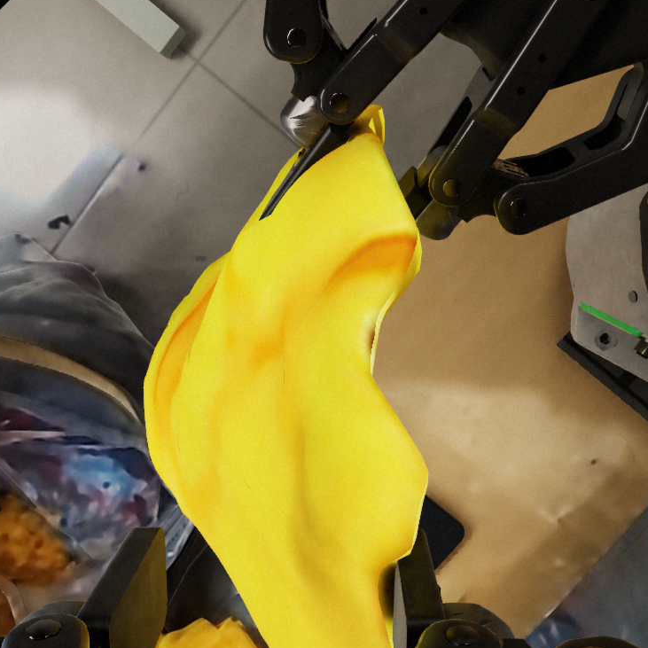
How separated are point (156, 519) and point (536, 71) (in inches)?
24.29

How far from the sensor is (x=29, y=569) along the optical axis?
0.690 m

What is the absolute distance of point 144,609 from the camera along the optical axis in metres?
0.144

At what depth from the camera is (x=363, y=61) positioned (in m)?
0.192

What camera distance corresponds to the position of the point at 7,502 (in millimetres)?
687

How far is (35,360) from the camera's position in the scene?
2.284 feet

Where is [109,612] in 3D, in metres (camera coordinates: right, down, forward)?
(-0.035, 0.047, 0.125)

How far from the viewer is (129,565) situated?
0.461 feet

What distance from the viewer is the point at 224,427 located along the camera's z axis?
0.208m

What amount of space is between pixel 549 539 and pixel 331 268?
51.4 cm

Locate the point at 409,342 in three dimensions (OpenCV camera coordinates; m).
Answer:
(0.066, 0.014, 0.587)

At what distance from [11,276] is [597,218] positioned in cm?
67.2

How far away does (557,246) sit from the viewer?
572mm

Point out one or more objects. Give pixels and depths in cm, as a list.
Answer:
- tan strap (45, 361): 70.2 cm
- crumpled yellow cloth (226, 363): 20.8 cm

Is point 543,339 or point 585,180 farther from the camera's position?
point 543,339

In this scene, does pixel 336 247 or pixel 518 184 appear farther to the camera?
pixel 518 184

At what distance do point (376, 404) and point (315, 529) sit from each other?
0.029m

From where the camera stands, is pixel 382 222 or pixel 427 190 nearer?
pixel 382 222
